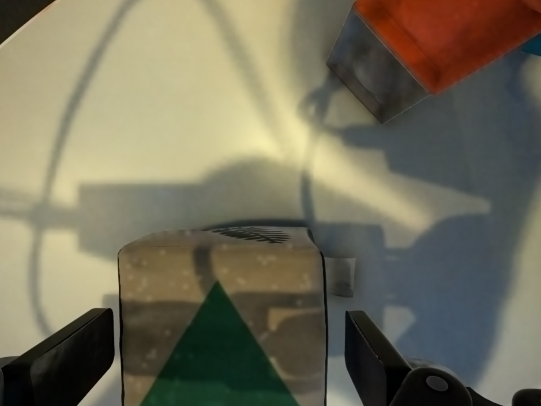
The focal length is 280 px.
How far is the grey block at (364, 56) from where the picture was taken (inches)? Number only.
6
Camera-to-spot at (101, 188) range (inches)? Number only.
7
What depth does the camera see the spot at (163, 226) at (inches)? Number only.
7
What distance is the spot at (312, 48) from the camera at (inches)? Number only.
7
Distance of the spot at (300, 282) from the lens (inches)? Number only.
4
